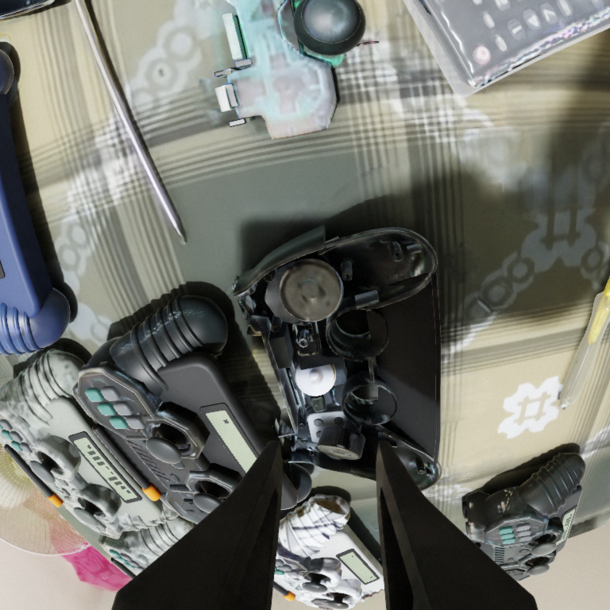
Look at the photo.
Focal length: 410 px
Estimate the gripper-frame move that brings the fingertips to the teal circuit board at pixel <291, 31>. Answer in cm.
1.4 centimetres left, then 13.2 centimetres up, then 7.1 centimetres forward
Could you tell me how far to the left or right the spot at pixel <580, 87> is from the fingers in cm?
11.4 centimetres right
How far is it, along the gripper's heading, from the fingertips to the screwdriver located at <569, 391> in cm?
7.7 centimetres
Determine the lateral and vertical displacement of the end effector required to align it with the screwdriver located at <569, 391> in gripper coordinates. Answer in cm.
14.5 centimetres right, then 4.7 centimetres down
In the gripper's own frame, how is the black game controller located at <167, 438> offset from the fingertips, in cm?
7.9 centimetres left, then 3.8 centimetres down, then 3.6 centimetres forward
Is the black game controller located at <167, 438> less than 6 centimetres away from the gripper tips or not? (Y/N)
N
